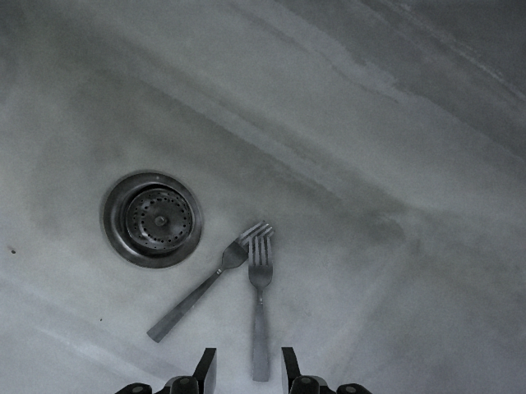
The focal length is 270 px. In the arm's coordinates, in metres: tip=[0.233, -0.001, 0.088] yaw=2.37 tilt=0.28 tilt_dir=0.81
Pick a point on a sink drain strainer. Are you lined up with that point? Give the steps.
Sink drain strainer: pixel (167, 225)
Where the gripper would land: (255, 267)
Error right in the image ≈ -0.114 m
Error up in the image ≈ 0.041 m
Image right, in the arm's axes = (cos(yaw), sin(yaw)) = (cos(2.37), sin(2.37)) = (-0.717, 0.697)
Image up, in the arm's axes = (-sin(yaw), cos(yaw)) = (-0.697, -0.717)
Move = error right × image right + error up × image up = -0.114 × (-0.717, 0.697) + 0.041 × (-0.697, -0.717) = (0.053, -0.109) m
Target = tip + move = (0.233, -0.001) + (0.053, -0.109) = (0.286, -0.110) m
Distance to move = √(0.053² + (-0.109)²) = 0.121 m
Lined up (within 0.02 m)? 0.121 ≥ 0.02, so no
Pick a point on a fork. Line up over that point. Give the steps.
Fork: pixel (260, 370)
Where the gripper would land: (255, 267)
Error right in the image ≈ 0.004 m
Error up in the image ≈ -0.126 m
Image right, in the arm's axes = (cos(yaw), sin(yaw)) = (cos(2.37), sin(2.37)) = (-0.717, 0.697)
Image up, in the arm's axes = (-sin(yaw), cos(yaw)) = (-0.697, -0.717)
Move = error right × image right + error up × image up = 0.004 × (-0.717, 0.697) + (-0.126) × (-0.697, -0.717) = (0.085, 0.093) m
Target = tip + move = (0.233, -0.001) + (0.085, 0.093) = (0.318, 0.092) m
Distance to move = √(0.085² + 0.093²) = 0.126 m
Lined up already (within 0.02 m)? 0.126 ≥ 0.02, so no
